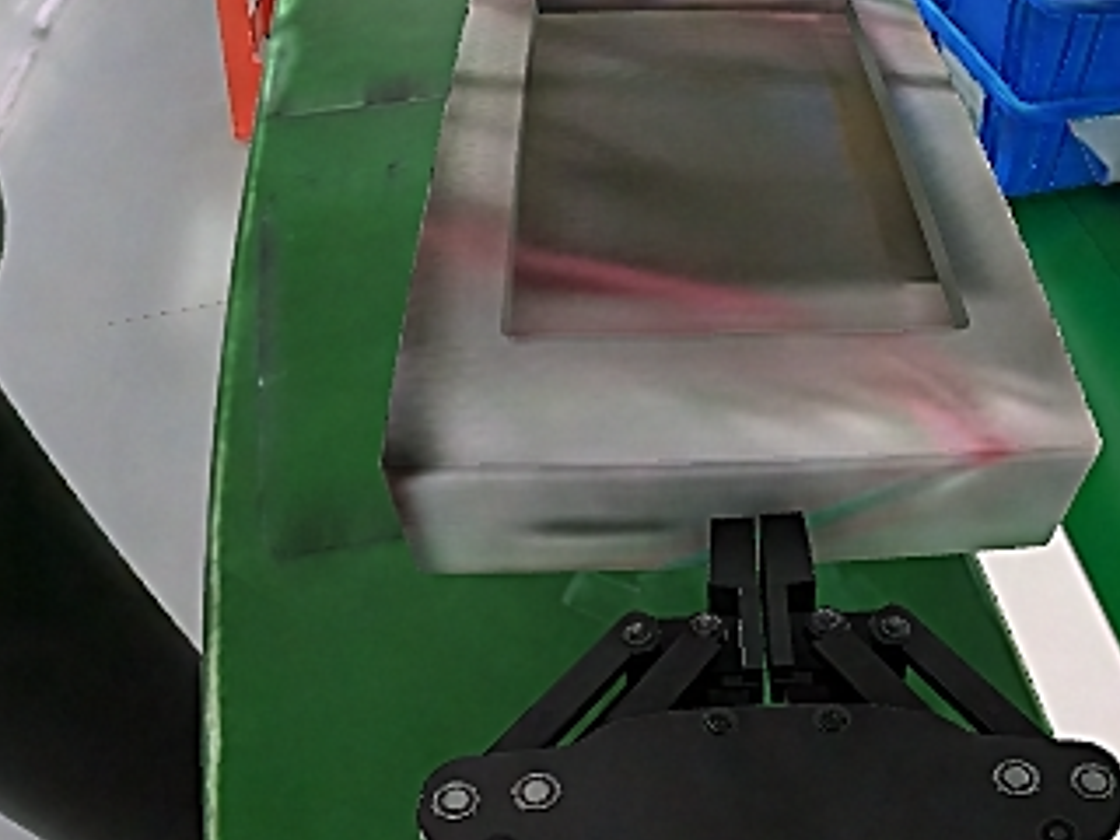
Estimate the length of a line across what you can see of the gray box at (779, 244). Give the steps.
True span ≈ 12.1 cm
Endpoints: (417, 254), (1021, 238)
Span in pixels = √((1021 − 417)² + (254 − 238)²) = 604 px
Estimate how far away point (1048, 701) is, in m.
0.346
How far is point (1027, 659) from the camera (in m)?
0.358
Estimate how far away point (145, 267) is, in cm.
159.4
